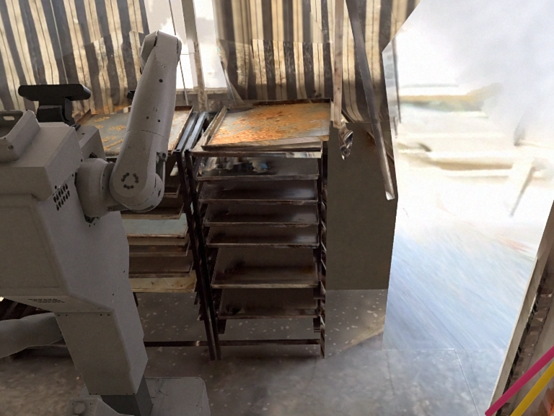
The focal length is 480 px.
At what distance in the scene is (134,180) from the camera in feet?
3.99

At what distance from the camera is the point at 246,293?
7.552ft

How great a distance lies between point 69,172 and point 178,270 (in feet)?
3.33

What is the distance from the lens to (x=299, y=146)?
5.649 feet

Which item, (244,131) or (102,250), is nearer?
(102,250)

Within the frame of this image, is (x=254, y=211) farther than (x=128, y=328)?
Yes

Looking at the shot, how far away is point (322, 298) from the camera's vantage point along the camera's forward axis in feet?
6.91

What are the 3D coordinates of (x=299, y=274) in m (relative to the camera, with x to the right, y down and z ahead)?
(0.096, 0.293, 2.084)

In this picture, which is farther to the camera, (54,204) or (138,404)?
(138,404)

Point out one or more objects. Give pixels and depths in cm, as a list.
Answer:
- pink rod [537, 369]: 139.9 cm
- crumb tray [231, 129]: 186.3 cm

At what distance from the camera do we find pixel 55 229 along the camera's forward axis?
109.0 centimetres

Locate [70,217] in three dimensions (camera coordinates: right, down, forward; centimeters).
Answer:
(-49.9, 2.2, 116.1)

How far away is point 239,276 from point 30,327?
852mm

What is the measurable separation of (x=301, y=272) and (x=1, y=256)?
1251 mm

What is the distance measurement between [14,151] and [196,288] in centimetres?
171.5

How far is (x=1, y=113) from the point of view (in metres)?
1.06

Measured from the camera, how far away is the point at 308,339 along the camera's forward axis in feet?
7.44

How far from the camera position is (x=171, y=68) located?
4.345ft
